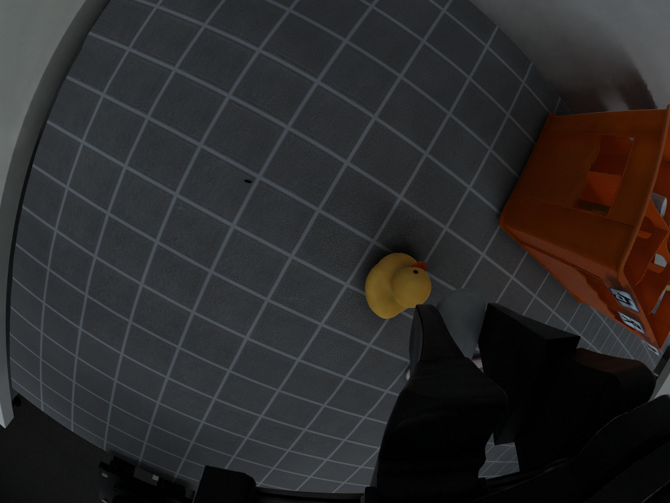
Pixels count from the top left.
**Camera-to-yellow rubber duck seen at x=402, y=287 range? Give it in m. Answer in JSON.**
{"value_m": 0.199}

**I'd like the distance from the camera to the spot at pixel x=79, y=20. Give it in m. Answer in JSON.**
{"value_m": 0.134}

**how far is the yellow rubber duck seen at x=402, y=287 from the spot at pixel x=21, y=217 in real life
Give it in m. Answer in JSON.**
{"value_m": 0.326}

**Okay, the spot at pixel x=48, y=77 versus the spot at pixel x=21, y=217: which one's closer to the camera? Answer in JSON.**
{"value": "spot at pixel x=48, y=77"}

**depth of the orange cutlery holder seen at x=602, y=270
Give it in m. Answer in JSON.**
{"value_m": 0.144}

